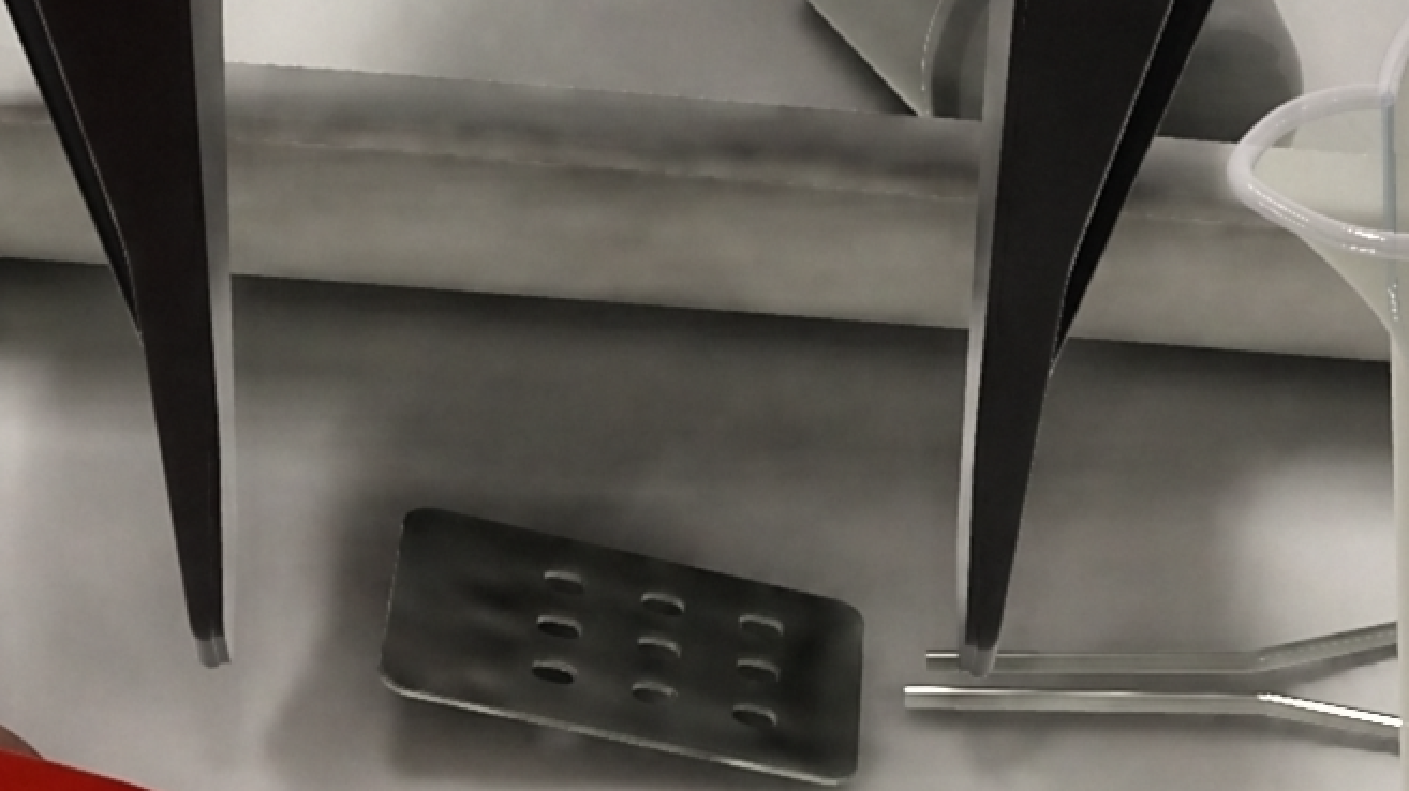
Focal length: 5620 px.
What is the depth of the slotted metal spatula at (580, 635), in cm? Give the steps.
Actual size ≈ 4.5 cm
Endpoints: (390, 595), (859, 694)
Apparent size = √((859 - 390)² + (694 - 595)²) = 479 px
Distance from the camera = focal length · actual size / apparent size = 5620 · 4.5 / 479 = 52.8 cm
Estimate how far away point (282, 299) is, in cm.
58.0
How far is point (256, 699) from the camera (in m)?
0.525
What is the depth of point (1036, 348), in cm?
49.5
